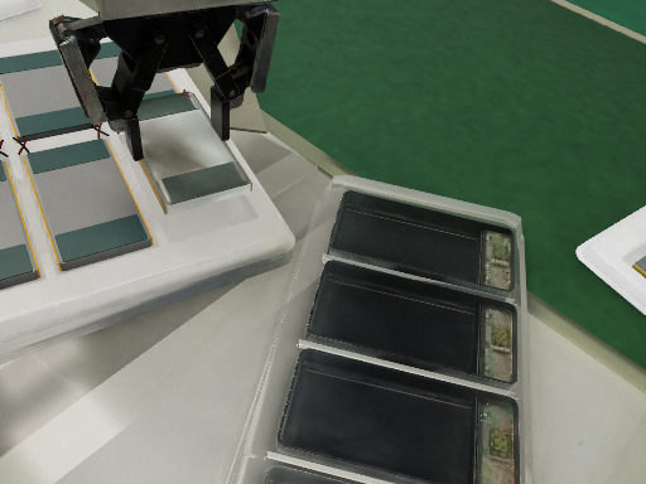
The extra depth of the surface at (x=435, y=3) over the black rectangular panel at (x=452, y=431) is 16.5 in.
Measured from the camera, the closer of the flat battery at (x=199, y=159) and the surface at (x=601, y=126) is the flat battery at (x=199, y=159).
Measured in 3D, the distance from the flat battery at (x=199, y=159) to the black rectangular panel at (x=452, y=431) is 10.0 in.
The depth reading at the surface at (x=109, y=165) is 18.6 in.
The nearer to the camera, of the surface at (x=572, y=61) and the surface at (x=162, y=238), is the surface at (x=162, y=238).
